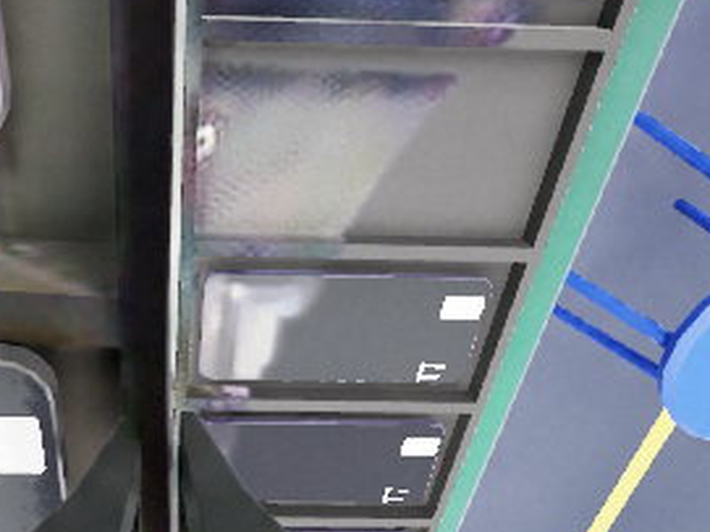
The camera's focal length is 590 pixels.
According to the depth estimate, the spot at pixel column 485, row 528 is 179.0 centimetres from the camera.
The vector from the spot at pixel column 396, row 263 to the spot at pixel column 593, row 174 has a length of 11.2 centimetres.
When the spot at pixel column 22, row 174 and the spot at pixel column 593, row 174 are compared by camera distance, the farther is the spot at pixel column 593, row 174.
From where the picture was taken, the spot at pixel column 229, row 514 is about 7.1 centimetres away.
